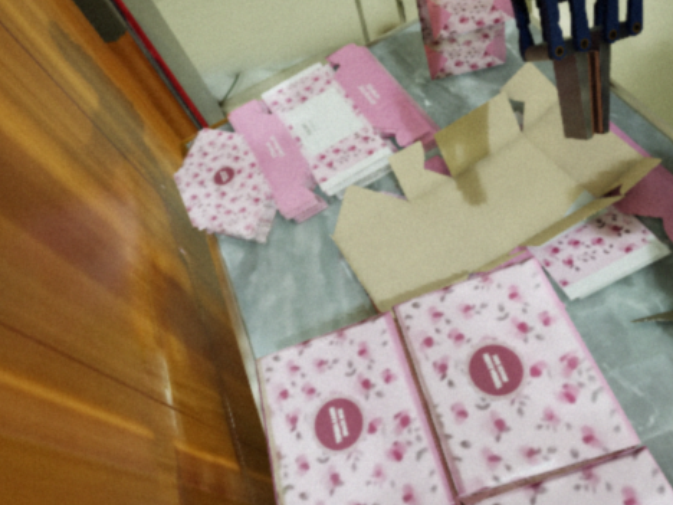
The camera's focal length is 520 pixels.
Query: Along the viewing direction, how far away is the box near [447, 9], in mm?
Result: 726
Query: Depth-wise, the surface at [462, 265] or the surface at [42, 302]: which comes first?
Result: surface at [42, 302]
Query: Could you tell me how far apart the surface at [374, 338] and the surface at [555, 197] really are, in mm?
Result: 379
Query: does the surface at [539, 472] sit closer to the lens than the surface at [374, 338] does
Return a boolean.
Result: true
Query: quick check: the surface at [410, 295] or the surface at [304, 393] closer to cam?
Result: surface at [304, 393]
